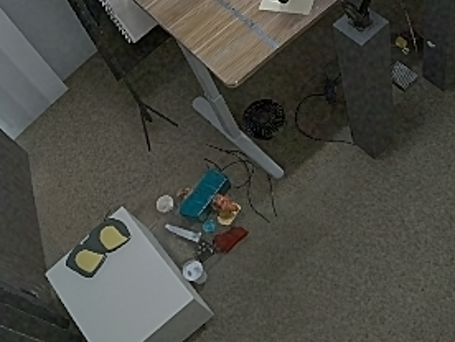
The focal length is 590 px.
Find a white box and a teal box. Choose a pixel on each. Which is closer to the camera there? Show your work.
White box: at (140, 318), depth: about 226.3 cm
Teal box: at (215, 182), depth: about 269.7 cm
Compare the depths: 226.3 < 269.7
Closer: white box
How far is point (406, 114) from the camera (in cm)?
279.5
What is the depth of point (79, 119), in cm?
308.2
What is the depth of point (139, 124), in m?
3.003
